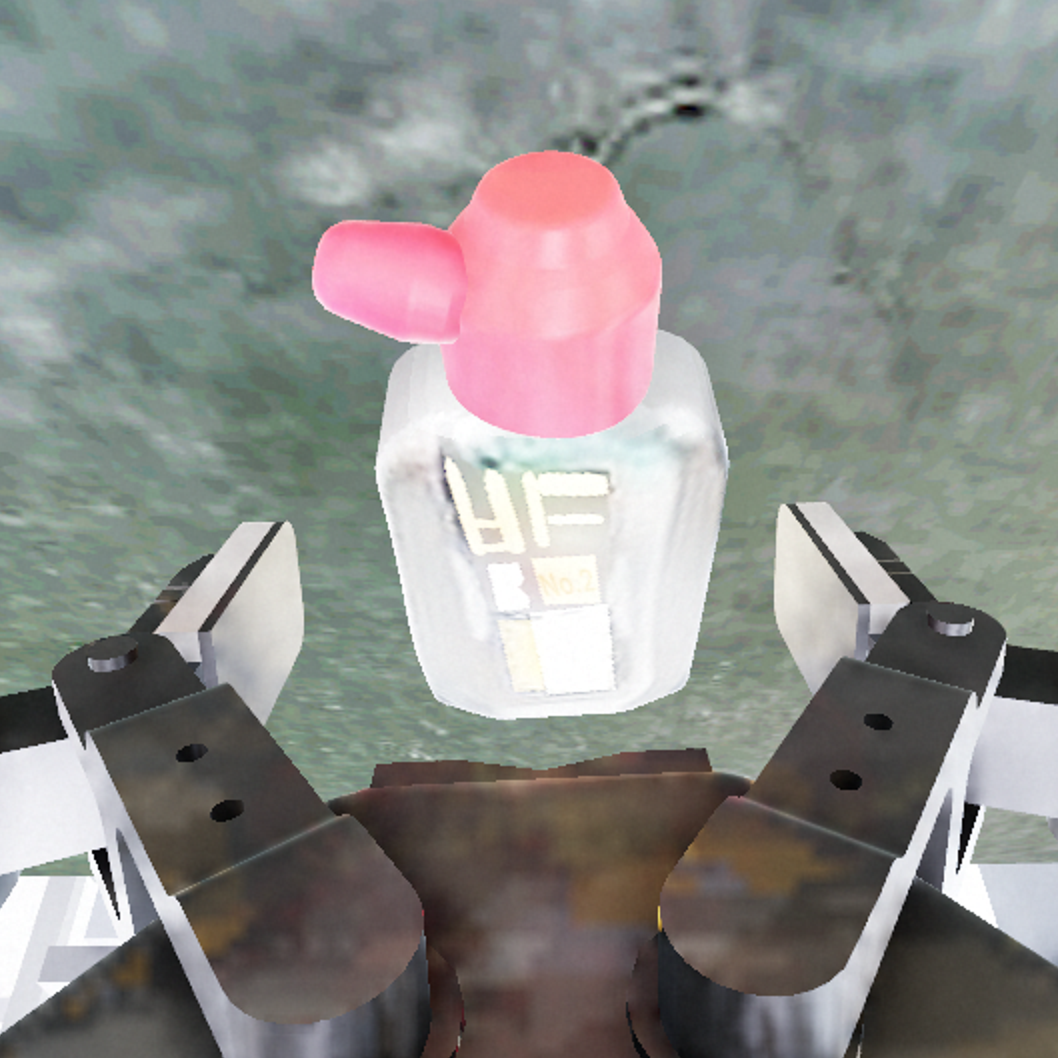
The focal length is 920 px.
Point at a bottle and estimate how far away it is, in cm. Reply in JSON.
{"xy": [587, 575], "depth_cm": 13.7}
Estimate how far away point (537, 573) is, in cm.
13.6
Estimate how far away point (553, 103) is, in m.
0.115
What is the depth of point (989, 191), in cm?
12.9
